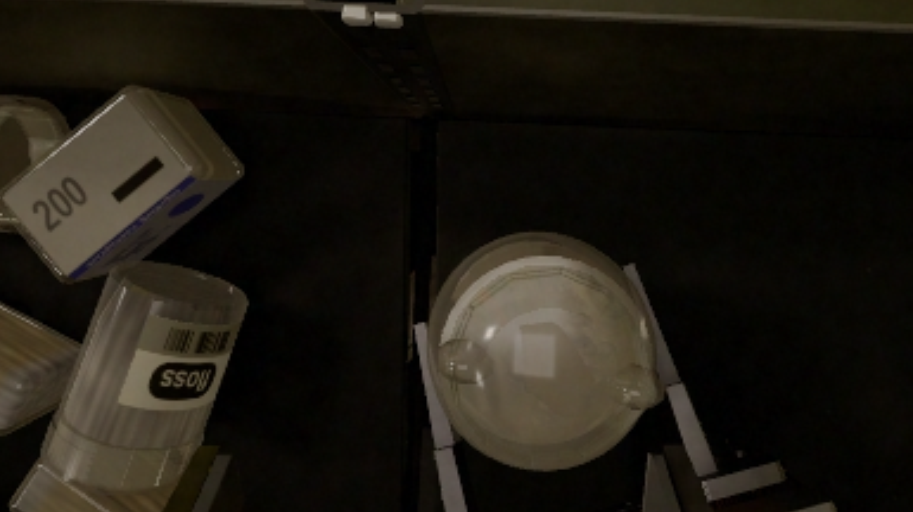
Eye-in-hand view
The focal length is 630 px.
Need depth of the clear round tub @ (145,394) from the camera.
Around 25.8cm.
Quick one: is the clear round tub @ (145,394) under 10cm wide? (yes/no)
yes
